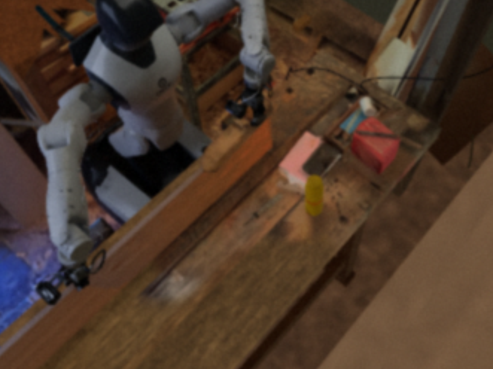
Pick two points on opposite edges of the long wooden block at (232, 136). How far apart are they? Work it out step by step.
True size ≈ 34.5 cm
Edge pixels: (202, 169), (268, 99)
Size in pixels = √((268 − 202)² + (169 − 99)²) = 96 px
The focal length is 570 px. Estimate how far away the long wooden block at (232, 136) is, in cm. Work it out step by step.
Distance = focal length × true size / size in pixels = 570 × 34.5 / 96 = 204.8 cm
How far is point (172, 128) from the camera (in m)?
2.343
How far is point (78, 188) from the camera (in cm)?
161.3
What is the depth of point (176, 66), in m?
2.025
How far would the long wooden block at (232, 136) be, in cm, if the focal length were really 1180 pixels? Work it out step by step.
Distance = focal length × true size / size in pixels = 1180 × 34.5 / 96 = 424.1 cm
